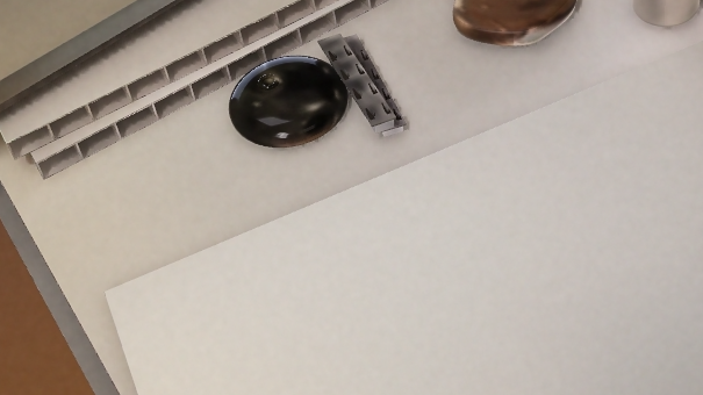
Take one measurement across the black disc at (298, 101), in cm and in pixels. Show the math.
Physical size ≈ 8.5 cm
Edges: (228, 101), (348, 101)
Apparent size = 348 - 228 = 120 px
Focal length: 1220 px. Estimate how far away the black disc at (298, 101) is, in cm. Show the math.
Depth = focal length * physical size / apparent size = 1220 * 8.5 / 120 = 86.4 cm
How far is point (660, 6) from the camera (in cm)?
83.6
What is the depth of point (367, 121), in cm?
84.0
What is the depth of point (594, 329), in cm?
66.9
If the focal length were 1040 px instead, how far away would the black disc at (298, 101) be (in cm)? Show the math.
Depth = focal length * physical size / apparent size = 1040 * 8.5 / 120 = 73.7 cm
